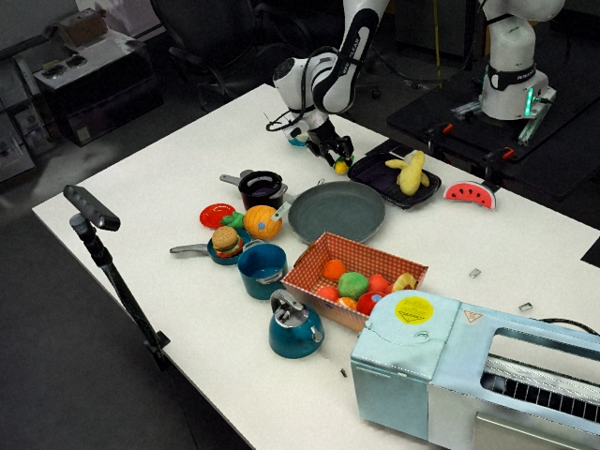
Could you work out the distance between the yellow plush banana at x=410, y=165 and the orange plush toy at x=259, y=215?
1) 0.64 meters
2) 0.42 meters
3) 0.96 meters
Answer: 2
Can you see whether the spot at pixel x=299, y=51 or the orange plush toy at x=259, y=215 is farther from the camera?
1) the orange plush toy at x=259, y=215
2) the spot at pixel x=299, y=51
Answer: 2
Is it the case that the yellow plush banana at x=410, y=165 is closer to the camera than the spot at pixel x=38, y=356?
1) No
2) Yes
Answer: 2
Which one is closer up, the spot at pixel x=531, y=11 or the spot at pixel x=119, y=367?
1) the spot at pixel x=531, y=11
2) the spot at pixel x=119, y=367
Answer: 1
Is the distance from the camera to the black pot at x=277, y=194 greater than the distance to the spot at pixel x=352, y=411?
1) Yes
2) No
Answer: 1
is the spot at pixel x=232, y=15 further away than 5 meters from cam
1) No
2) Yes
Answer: 1
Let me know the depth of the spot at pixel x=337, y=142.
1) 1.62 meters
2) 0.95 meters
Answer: 1
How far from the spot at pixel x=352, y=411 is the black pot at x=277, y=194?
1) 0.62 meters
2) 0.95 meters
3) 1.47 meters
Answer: 1
